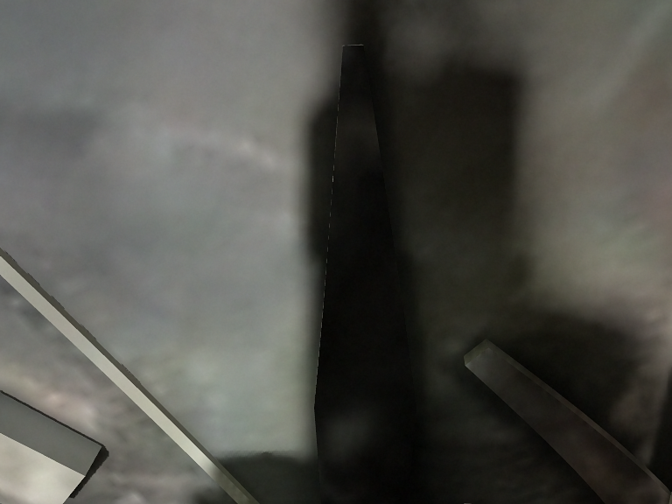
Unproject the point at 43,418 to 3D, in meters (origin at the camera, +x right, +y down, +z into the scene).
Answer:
(-0.062, 0.035, 0.105)

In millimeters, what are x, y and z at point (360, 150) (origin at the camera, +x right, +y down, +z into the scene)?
(4, -16, 79)

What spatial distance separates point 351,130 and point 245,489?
86 millimetres

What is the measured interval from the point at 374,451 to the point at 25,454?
7.0 cm

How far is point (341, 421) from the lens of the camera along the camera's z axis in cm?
9.8

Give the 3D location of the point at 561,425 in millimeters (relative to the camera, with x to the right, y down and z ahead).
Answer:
(45, 35, 100)

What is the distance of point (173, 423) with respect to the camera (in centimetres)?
10.5

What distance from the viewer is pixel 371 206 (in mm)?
82

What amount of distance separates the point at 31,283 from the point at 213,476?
0.06m

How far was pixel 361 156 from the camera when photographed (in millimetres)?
79

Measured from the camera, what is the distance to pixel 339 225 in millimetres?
83

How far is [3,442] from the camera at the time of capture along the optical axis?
98 mm

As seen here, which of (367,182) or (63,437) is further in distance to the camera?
(63,437)

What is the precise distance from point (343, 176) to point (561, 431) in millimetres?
69

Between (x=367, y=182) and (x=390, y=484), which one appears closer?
(x=367, y=182)

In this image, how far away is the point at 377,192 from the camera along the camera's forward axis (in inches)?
3.20

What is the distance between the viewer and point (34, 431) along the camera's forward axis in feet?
0.33

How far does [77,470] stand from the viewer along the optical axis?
101 millimetres

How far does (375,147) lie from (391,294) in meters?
0.03

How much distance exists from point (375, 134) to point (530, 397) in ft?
0.20

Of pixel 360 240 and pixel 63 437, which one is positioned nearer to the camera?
pixel 360 240
